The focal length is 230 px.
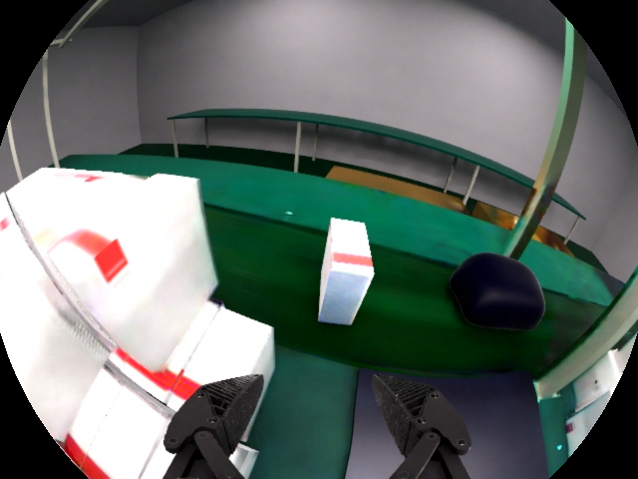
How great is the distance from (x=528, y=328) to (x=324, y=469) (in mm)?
506

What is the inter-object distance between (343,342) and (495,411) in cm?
30.9

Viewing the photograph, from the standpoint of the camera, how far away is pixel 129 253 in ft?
0.381

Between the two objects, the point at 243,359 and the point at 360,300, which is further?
the point at 360,300

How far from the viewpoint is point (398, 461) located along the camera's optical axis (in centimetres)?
18.4

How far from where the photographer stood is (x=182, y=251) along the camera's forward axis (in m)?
0.176

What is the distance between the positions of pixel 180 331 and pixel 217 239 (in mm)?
383

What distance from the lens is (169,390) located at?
0.469ft

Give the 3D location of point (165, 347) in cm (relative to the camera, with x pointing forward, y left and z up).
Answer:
(16.3, 14.3, -10.1)

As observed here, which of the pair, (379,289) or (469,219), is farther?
(469,219)

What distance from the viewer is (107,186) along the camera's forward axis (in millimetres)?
162

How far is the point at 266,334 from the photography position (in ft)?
0.691

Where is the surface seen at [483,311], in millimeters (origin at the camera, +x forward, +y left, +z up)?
(348, -320, -140)

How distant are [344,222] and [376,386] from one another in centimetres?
29.9

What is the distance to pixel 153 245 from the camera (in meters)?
0.139

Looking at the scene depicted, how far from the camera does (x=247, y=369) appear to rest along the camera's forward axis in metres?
0.177

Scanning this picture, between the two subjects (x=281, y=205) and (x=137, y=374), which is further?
(x=281, y=205)

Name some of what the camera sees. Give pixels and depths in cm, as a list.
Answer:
- white box (141, 237): 12.5 cm
